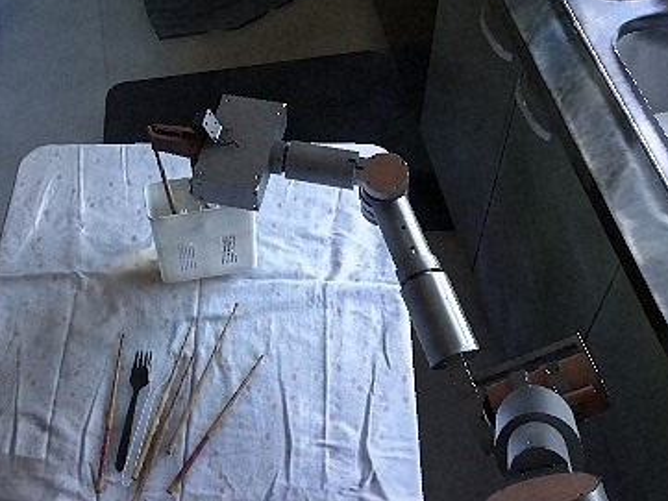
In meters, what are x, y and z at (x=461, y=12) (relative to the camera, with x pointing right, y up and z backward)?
(0.252, 0.479, -1.943)

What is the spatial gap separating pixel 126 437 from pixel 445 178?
121.2 cm

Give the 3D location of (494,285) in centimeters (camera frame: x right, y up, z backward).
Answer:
(32.2, -6.9, -201.9)

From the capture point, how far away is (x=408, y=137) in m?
2.571

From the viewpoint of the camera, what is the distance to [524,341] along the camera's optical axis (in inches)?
74.64

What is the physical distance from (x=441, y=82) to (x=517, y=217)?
1.542 feet

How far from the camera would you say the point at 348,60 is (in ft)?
8.995

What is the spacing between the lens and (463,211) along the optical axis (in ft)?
7.061

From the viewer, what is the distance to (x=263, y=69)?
106.85 inches

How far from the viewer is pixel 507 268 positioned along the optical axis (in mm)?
1922

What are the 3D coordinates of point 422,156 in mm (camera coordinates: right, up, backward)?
(227, 248, -2535)

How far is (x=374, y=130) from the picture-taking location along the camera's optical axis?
258.4cm

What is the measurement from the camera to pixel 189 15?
9.302 feet

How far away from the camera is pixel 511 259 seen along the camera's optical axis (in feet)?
6.207
